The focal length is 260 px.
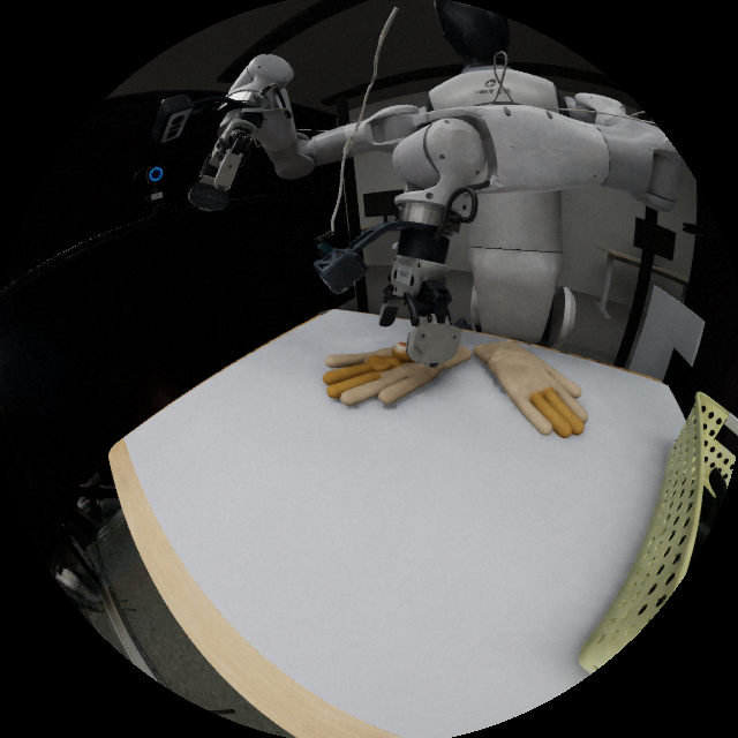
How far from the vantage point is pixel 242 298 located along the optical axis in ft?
3.78

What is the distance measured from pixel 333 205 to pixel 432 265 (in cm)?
164.5

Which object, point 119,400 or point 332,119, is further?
point 332,119

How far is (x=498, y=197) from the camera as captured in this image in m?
0.37

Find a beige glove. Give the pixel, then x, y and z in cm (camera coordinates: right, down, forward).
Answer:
(401,375), at (3.9, 0.8, 30.8)

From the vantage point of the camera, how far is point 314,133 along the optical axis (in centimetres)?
113.0

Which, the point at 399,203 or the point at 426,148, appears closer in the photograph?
the point at 426,148

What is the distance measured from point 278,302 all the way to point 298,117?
1223 millimetres

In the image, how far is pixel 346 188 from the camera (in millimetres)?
1598

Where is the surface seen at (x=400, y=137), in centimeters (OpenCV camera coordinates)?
(7.3, -53.6, 43.2)

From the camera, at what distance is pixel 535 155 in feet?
0.51

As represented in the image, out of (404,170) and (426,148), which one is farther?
(404,170)

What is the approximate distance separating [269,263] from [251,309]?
0.26 metres

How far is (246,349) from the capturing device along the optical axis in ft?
4.16

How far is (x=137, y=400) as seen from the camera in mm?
785

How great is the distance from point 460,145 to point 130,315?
1.17 m

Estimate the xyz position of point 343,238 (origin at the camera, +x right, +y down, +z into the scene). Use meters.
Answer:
(-0.183, -0.925, 1.676)

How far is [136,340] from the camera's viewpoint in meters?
0.76
